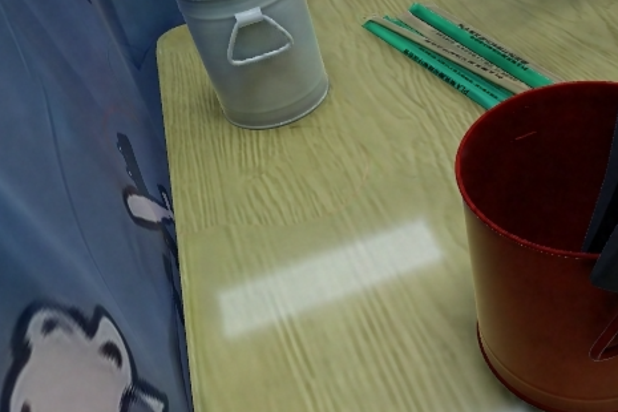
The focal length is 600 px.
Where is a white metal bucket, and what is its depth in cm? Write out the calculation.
Position in the image: (254, 39)
Edge pixels: (199, 53), (310, 16)
Span in the image = √((310 − 199)² + (53 − 16)²) = 117 px
Real span ≈ 9.0 cm
Distance = focal length × real span / span in the image = 600 × 9.0 / 117 = 46.2 cm
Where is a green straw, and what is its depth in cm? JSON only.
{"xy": [425, 59], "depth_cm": 50.5}
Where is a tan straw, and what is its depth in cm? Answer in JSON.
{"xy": [451, 19], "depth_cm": 54.4}
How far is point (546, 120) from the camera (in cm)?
26.7
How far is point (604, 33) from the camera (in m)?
0.493
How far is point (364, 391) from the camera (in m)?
0.305
